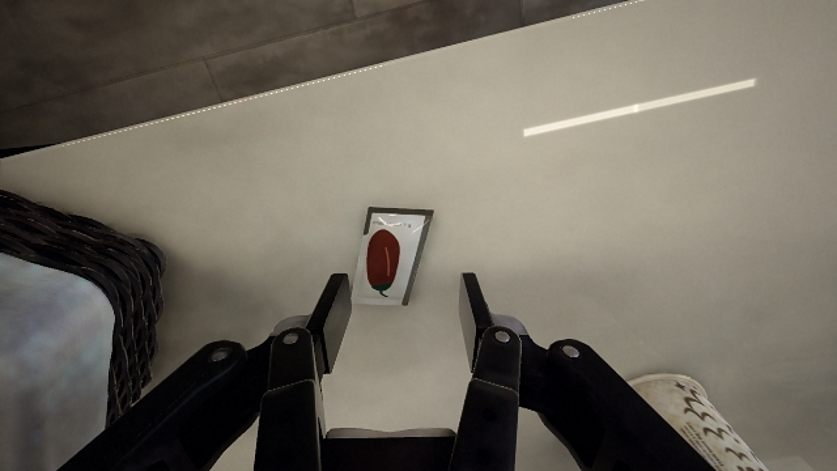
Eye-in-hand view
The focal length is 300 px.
Pixel (136,325) is positioned to the gripper's left.
The hand is nearer to either pixel (667,62) or the small packet, and that one is the small packet.
Along the gripper's pointing direction, pixel (136,325) lies ahead of the fingertips by 0.7cm.
Relative to my fingers, pixel (139,385) is on my left.
Measured along the approach axis, the fingertips are short of pixel (139,385) by 1.4cm.
